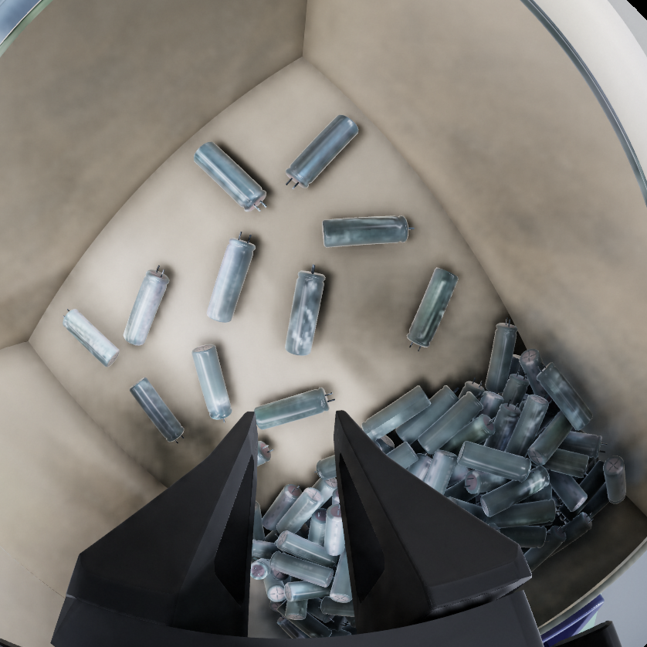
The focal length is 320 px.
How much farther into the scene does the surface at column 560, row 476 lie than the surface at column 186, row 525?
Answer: Roughly 0.090 m.
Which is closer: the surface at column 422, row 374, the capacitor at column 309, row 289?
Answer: The capacitor at column 309, row 289.
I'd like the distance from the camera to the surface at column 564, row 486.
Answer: Roughly 0.127 m.
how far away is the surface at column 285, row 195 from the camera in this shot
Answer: Roughly 0.148 m.
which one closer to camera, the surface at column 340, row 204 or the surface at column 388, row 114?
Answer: The surface at column 388, row 114.
